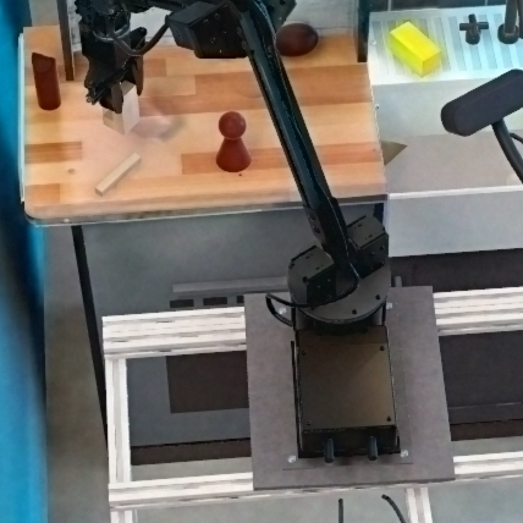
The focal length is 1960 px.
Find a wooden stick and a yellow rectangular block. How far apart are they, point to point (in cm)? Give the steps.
Wooden stick: pixel (116, 176), depth: about 213.7 cm
Yellow rectangular block: pixel (424, 49), depth: about 223.7 cm
Gap in the image plane: about 37.3 cm
Depth gap = 223.7 - 213.7 = 10.0 cm
Straight-line distance = sqrt(gap in the image plane^2 + depth gap^2) = sqrt(37.3^2 + 10.0^2) = 38.6 cm
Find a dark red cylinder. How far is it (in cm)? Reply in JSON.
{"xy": [48, 93], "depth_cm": 218.7}
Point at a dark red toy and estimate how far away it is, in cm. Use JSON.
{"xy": [232, 127], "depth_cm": 210.9}
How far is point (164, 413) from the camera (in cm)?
245.8
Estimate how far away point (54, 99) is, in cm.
219.8
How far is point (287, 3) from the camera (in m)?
1.757
